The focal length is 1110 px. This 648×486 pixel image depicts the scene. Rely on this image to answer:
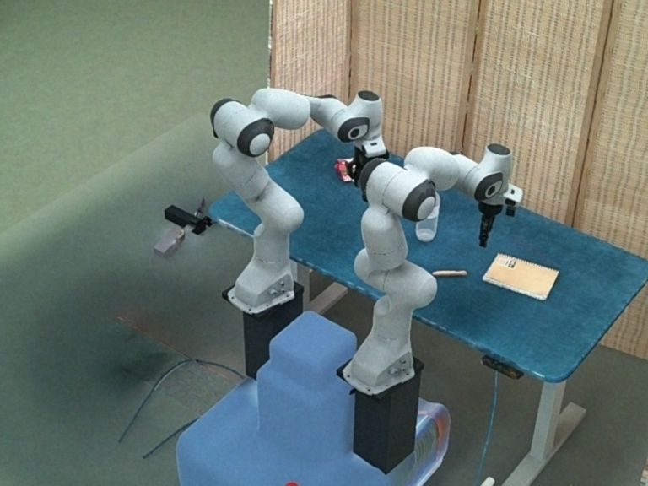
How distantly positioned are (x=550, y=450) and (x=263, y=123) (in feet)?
5.69

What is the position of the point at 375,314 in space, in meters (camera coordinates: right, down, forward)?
(0.147, 0.205, 3.198)

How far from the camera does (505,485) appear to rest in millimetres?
3896

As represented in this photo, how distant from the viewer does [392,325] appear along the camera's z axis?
10.413ft

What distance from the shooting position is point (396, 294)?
10.099ft

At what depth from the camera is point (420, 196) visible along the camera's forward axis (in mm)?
2818

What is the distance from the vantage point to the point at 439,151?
9.632ft

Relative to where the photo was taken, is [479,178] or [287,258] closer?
[479,178]

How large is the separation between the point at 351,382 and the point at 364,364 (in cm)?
7.2

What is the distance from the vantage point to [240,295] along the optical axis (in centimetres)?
351.5

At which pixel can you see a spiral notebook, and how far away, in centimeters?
(517, 271), 368.2 centimeters

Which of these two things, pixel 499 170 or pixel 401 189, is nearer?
pixel 401 189

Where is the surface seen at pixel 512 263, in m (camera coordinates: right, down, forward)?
(0.628, 0.069, 3.712)

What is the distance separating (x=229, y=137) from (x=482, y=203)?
0.78 meters

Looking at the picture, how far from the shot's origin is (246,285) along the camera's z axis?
137.66 inches

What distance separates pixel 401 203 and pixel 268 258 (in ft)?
2.44

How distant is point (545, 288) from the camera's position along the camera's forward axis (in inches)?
142.31
